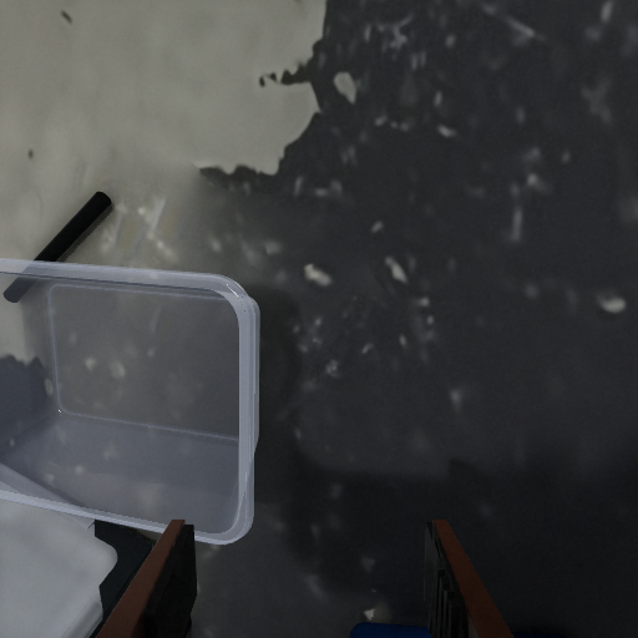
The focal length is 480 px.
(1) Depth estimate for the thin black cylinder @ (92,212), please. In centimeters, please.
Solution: 24.2cm
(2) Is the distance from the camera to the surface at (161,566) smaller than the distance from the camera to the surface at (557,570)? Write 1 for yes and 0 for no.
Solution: 1
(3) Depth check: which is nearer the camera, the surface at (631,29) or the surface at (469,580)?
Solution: The surface at (469,580)
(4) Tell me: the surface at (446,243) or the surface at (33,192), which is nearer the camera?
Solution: The surface at (446,243)
